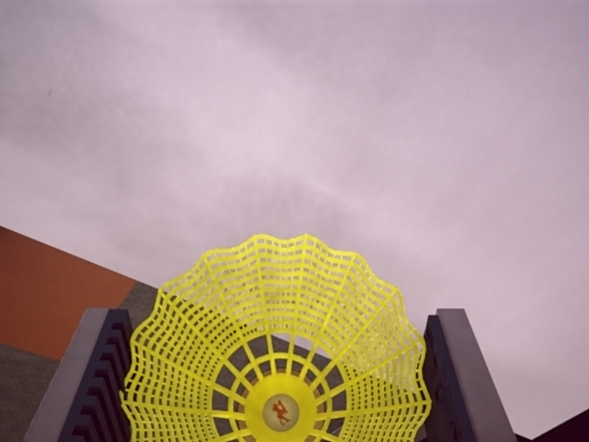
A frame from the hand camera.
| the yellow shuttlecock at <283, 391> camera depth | 16.6 cm |
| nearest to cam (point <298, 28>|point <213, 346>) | point <213, 346> |
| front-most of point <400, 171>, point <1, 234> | point <400, 171> |
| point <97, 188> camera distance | 24.4 cm |
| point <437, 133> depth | 23.4 cm |
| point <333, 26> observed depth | 20.1 cm |
